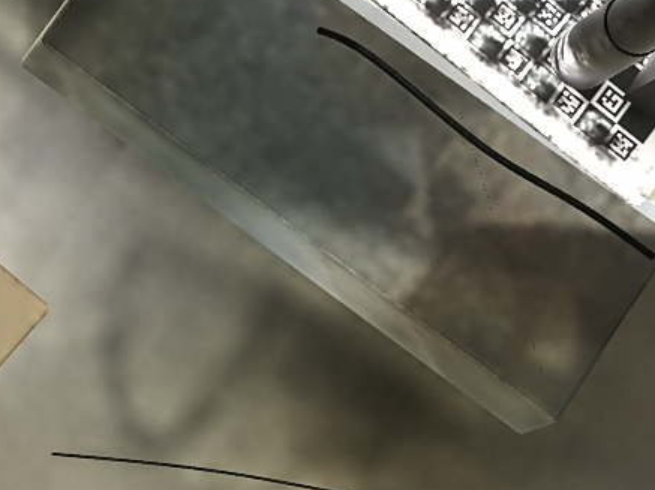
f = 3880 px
Taking depth into account, the surface at (444, 78) and the surface at (460, 66) are 0.69 m apart.
The distance from the camera to the surface at (600, 318) is 3.05 m.
The 3D distance between the surface at (246, 44) and the surface at (364, 80) comes to 0.10 m.
From the lens, the surface at (460, 66) is about 2.35 m away.
From the viewpoint of this photo, the surface at (444, 78) is 3.05 m away.
The estimated depth of the surface at (36, 250) from the camera is 3.03 m.
The distance from the camera to the surface at (111, 177) comes out to 3.06 m.
